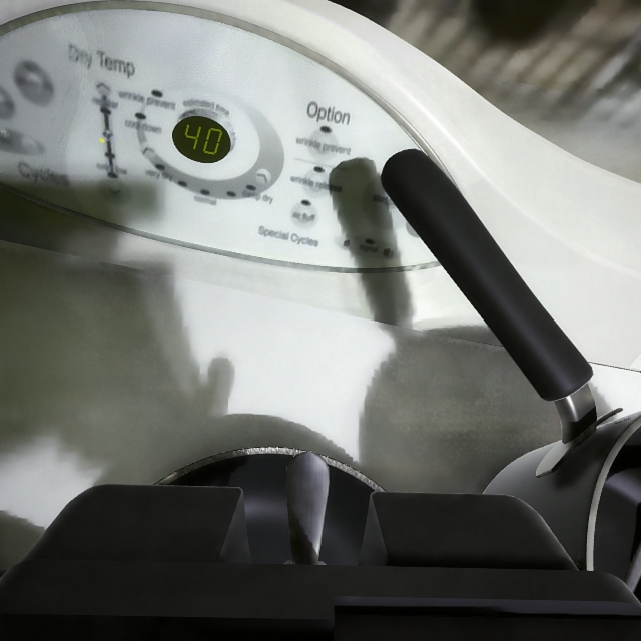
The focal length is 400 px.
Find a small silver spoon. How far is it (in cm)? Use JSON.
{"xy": [307, 468], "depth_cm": 15.3}
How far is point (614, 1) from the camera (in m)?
0.404
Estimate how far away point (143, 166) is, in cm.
25.2
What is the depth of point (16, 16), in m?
0.213
